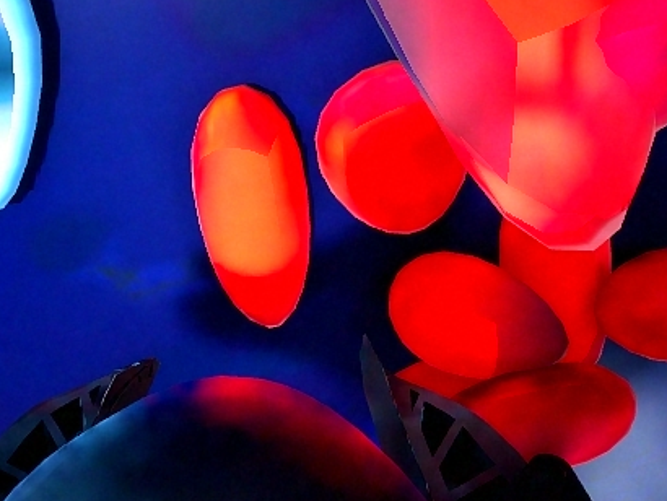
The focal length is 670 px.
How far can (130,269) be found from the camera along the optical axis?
280mm

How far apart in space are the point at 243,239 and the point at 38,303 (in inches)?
4.23

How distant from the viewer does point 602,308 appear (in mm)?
260

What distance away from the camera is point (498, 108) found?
192 mm

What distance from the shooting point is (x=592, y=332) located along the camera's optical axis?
274mm

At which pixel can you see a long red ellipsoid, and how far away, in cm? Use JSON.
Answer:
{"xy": [274, 241], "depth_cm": 25.1}

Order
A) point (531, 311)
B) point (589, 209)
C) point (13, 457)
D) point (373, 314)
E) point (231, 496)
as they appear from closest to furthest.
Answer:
point (231, 496) < point (13, 457) < point (589, 209) < point (531, 311) < point (373, 314)

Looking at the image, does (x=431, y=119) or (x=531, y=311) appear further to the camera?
(x=531, y=311)

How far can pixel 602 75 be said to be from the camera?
184 millimetres

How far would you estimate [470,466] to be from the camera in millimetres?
153

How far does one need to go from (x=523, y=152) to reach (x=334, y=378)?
0.553 ft

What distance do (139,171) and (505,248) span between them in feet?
0.477

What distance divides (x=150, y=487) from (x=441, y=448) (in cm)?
12.1

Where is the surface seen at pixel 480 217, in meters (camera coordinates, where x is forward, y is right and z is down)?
(0.286, 0.060, -0.014)

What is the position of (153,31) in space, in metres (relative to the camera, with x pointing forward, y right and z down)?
(0.226, -0.062, -0.075)

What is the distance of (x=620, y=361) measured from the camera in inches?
13.56

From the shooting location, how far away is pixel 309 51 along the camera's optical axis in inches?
9.34

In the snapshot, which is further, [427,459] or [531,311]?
[531,311]
